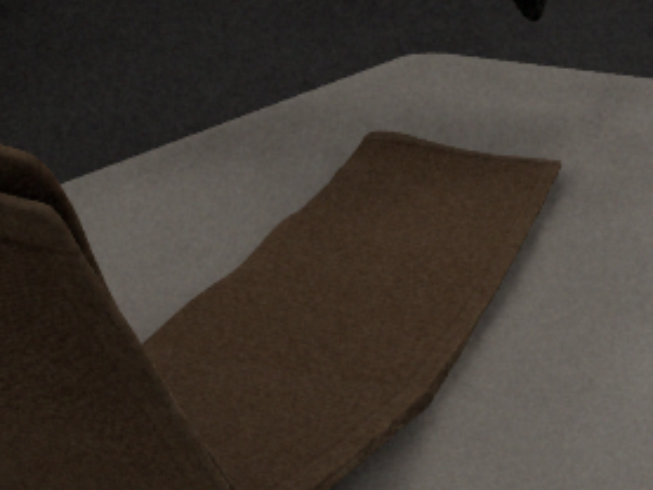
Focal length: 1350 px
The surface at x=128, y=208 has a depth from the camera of 95.9 cm.
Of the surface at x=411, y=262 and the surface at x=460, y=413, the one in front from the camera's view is the surface at x=460, y=413.
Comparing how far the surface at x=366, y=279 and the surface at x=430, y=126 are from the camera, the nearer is the surface at x=366, y=279.
